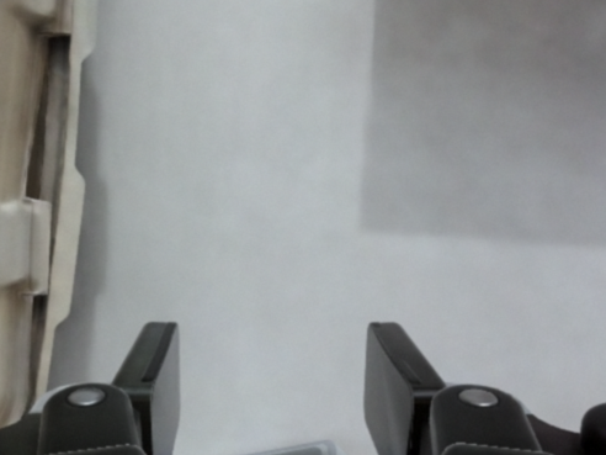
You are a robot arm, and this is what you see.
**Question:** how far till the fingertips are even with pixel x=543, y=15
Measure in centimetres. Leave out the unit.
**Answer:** 14.3

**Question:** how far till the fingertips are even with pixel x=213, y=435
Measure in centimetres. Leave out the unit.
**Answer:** 12.3

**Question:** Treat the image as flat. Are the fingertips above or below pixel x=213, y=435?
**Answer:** above

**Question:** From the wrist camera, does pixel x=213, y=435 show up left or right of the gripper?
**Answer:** left

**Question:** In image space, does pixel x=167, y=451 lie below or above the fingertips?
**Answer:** below

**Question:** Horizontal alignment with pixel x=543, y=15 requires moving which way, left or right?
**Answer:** right

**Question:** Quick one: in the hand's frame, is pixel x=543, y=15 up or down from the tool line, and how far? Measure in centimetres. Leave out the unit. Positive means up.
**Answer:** 9.4

